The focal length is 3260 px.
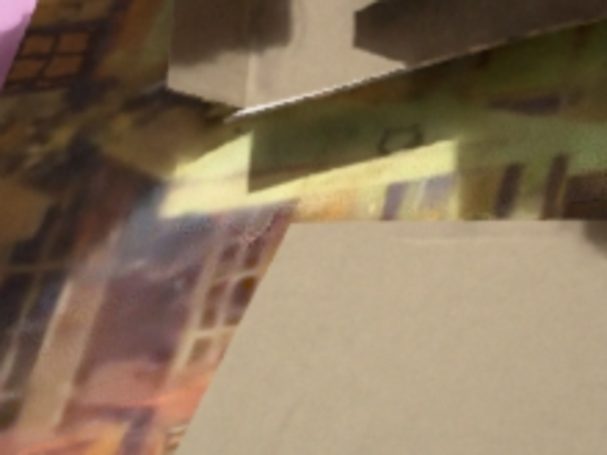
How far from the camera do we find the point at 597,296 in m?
0.835

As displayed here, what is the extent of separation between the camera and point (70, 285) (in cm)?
92.0

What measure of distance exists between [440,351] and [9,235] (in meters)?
0.161

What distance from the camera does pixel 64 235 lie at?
937 mm

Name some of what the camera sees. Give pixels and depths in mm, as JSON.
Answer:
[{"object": "flat brown cardboard sheet", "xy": [558, 420], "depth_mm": 810}]

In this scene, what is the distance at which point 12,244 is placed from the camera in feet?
3.095

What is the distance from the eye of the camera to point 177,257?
2.989ft

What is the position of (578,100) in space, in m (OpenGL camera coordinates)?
(0.075, 0.035, -0.894)

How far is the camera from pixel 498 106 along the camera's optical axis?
35.62 inches

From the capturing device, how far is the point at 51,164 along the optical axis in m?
0.963

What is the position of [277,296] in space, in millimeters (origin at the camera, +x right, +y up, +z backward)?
(-7, -19, -881)

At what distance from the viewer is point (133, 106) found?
0.967m

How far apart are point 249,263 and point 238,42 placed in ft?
0.285
